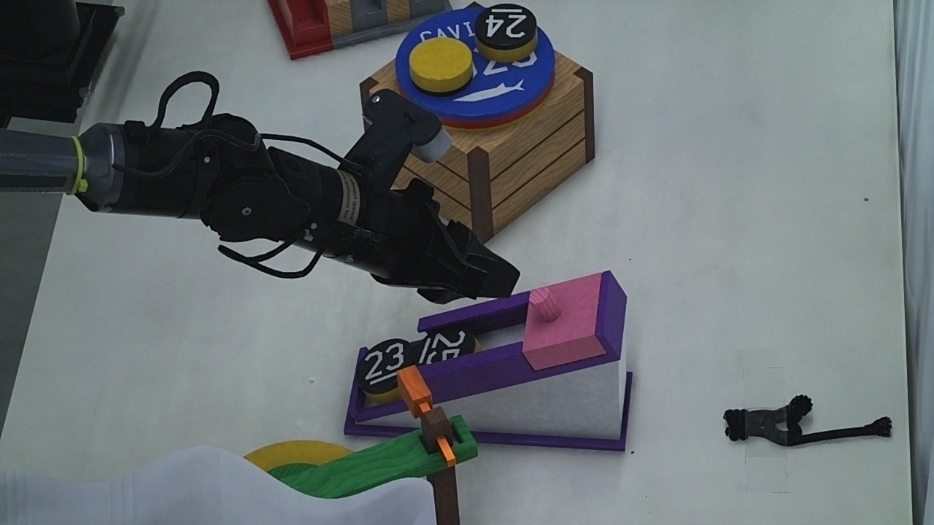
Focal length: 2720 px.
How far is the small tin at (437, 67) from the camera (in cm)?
215.9
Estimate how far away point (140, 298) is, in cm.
217.8
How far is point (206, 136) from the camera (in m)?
1.725
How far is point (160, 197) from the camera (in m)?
1.715
